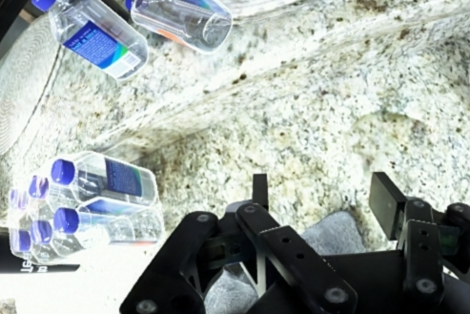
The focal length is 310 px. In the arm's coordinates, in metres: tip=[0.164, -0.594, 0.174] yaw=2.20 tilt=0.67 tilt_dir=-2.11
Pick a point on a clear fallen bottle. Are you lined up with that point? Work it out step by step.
Clear fallen bottle: pixel (209, 17)
Going straight down, the gripper lands at: (340, 212)
Offset right in the picture ≈ -0.108 m
Offset up in the picture ≈ 0.195 m
Picture right, in the arm's axes = (cos(yaw), sin(yaw)) = (cos(2.20), sin(2.20)) = (-0.589, 0.808)
Picture up, in the arm's axes = (-sin(yaw), cos(yaw)) = (-0.808, -0.589)
Move = offset right · picture right + offset up · picture up = -0.108 · (-0.589, 0.808) + 0.195 · (-0.808, -0.589) = (-0.094, -0.202) m
Target = tip + move = (0.164, -0.594) + (-0.094, -0.202) = (0.070, -0.796) m
Distance to move = √((-0.094)² + (-0.202)²) = 0.223 m
Lined up (within 0.02 m)? 0.223 ≥ 0.02, so no
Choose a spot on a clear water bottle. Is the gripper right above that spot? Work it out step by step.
Clear water bottle: pixel (91, 17)
Going straight down, the gripper lands at: (340, 212)
Offset right in the picture ≈ -0.224 m
Offset up in the picture ≈ 0.197 m
Picture right, in the arm's axes = (cos(yaw), sin(yaw)) = (cos(2.20), sin(2.20)) = (-0.589, 0.808)
Picture up, in the arm's axes = (-sin(yaw), cos(yaw)) = (-0.808, -0.589)
Move = offset right · picture right + offset up · picture up = -0.224 · (-0.589, 0.808) + 0.197 · (-0.808, -0.589) = (-0.027, -0.297) m
Target = tip + move = (0.164, -0.594) + (-0.027, -0.297) = (0.137, -0.891) m
Distance to move = √((-0.027)² + (-0.297)²) = 0.298 m
Lined up (within 0.02 m)? 0.298 ≥ 0.02, so no
